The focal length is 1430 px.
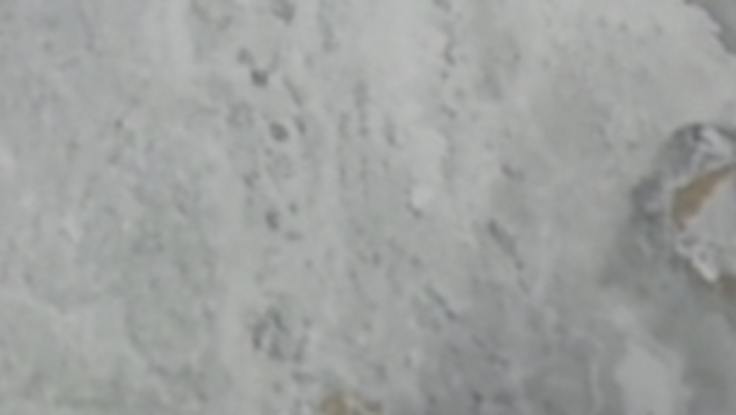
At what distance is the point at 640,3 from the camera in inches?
7.62

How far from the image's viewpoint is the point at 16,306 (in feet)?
0.61

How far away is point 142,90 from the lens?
195mm

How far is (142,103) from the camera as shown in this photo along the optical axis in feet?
0.64

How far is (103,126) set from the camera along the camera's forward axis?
194 millimetres

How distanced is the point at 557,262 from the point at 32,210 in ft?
0.23

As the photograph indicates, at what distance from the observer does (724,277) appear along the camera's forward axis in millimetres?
182

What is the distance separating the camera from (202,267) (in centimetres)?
18.7

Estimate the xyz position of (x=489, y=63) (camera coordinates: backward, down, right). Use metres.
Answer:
(-0.192, -0.019, 0.016)

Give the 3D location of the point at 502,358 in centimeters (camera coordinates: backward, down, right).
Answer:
(-18.1, 1.9, 1.7)

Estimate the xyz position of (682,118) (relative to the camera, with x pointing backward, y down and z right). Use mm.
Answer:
(-188, -12, 42)

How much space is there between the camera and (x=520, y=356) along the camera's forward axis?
181mm

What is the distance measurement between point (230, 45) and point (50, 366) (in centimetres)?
4.9

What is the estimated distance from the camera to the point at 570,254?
184 mm
